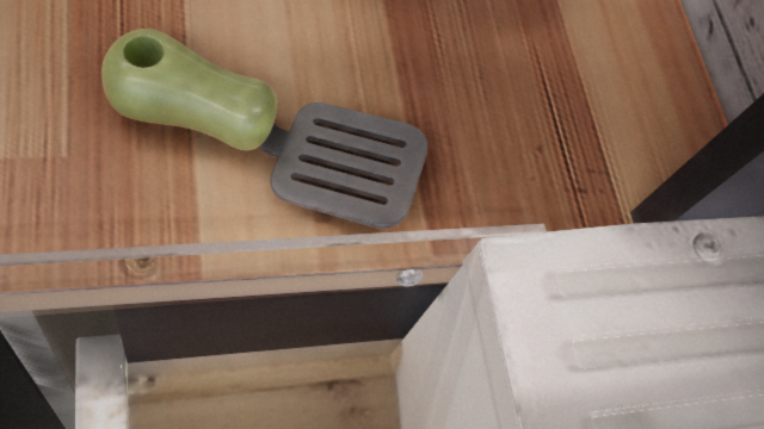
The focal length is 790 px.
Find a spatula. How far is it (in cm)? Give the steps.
Position in the image: (188, 93)
Edge pixels: (101, 71), (415, 188)
Size in pixels = sqrt((415 - 101)^2 + (188 - 71)^2) = 335 px
Physical size: about 8.3 cm
Depth = focal length * physical size / size in pixels = 790 * 8.3 / 335 = 19.6 cm
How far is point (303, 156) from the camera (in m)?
0.212
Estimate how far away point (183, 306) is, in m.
0.218
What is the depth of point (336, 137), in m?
0.214
